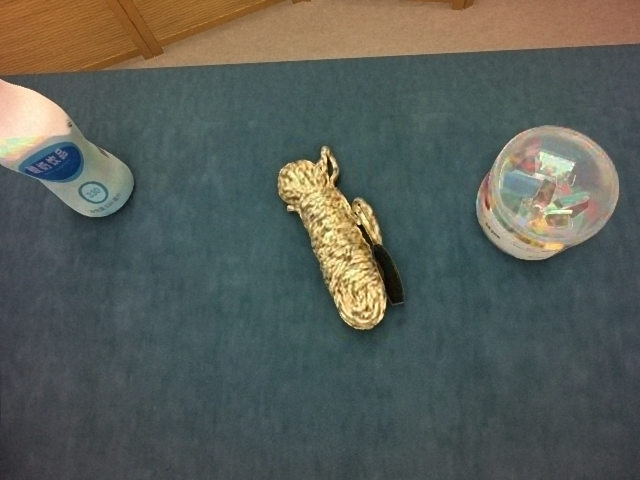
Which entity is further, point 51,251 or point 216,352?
point 51,251

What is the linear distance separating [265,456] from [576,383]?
0.896 feet

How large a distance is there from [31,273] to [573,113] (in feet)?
1.850

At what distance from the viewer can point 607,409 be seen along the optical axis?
377 millimetres

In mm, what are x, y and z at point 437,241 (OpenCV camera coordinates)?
(111, 1, 426)

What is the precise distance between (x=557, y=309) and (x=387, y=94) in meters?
0.266

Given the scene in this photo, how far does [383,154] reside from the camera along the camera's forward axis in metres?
0.454

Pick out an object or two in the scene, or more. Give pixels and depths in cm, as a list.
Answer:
- clear round tub [495,236]: 40.6 cm
- white bottle [34,128]: 33.2 cm

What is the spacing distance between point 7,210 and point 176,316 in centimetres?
22.0

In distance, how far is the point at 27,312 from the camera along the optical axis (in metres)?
0.437

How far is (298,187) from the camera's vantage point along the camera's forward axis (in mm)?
411

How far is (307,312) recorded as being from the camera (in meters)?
0.417

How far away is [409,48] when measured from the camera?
134.7 cm

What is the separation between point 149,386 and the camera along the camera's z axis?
409mm

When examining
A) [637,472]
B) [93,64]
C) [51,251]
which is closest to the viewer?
[637,472]

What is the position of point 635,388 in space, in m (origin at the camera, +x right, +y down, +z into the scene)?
(0.266, 0.125, 0.379)

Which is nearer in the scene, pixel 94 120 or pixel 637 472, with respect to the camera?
pixel 637 472

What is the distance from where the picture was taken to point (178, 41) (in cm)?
141.6
